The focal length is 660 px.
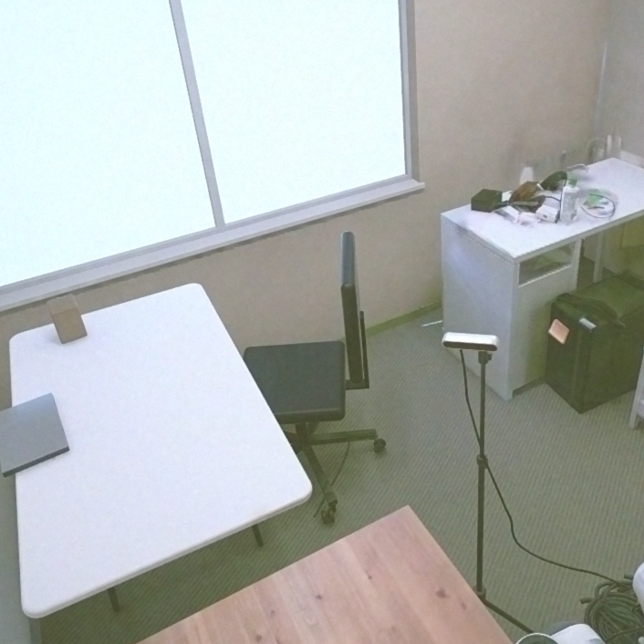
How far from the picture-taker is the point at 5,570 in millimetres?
2228

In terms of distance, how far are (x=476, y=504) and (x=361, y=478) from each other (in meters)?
0.474

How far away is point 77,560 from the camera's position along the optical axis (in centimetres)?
166.5

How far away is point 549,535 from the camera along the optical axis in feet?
7.955

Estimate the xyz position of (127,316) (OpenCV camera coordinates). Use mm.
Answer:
(-715, -26, 2527)

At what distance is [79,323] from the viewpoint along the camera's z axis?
7.885 ft

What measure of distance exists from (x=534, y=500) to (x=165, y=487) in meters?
1.457

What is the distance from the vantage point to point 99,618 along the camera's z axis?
7.873ft

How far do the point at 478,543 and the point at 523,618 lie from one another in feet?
1.997

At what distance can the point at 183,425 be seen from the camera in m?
2.005

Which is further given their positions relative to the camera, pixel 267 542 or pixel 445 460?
pixel 445 460

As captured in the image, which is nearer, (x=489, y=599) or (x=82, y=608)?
(x=489, y=599)

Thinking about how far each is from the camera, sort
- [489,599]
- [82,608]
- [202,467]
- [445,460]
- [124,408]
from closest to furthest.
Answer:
[202,467] < [124,408] < [489,599] < [82,608] < [445,460]

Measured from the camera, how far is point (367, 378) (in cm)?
255.2

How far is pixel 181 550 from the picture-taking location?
1653 millimetres

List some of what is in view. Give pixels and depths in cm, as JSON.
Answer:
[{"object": "white desk", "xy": [489, 265], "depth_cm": 275.9}, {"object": "office chair", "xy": [285, 378], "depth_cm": 257.6}, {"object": "white table", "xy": [156, 359], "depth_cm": 228.4}, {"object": "small brown block", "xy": [62, 312], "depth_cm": 235.4}, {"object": "laptop", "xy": [23, 436], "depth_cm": 201.5}]

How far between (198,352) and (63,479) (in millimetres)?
587

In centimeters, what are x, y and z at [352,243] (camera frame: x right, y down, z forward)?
(11.1, -28.2, 235.5)
